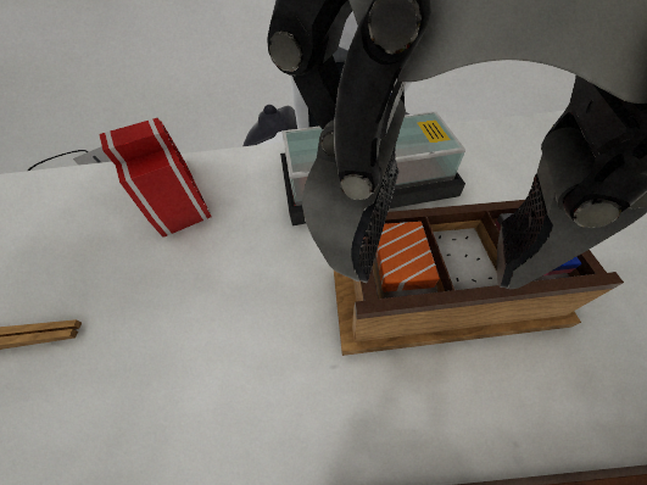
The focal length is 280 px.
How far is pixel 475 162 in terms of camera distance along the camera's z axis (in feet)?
0.89

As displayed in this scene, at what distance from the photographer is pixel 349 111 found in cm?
5.2

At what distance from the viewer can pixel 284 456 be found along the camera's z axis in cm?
15.3

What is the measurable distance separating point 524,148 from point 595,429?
0.835 feet

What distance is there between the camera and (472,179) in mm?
258

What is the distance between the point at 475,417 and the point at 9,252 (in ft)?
1.16

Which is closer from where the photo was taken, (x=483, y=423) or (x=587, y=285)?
(x=587, y=285)

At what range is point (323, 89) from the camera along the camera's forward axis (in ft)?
0.23

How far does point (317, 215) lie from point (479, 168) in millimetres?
257

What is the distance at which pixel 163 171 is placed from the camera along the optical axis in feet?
0.69

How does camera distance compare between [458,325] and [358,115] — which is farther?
[458,325]

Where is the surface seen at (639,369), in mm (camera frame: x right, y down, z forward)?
(194, 78, 158)

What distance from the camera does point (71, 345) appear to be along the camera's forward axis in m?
0.20

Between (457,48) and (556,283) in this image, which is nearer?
(457,48)

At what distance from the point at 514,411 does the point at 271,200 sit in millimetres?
230

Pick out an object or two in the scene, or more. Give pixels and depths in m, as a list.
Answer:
- tray (431,194): 0.236 m
- salmon (414,257): 0.148 m
- chopsticks (3,338): 0.194 m
- band (165,207): 0.223 m

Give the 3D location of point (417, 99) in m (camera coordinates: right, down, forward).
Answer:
(0.582, -0.880, 1.636)

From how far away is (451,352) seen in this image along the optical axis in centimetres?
17.3
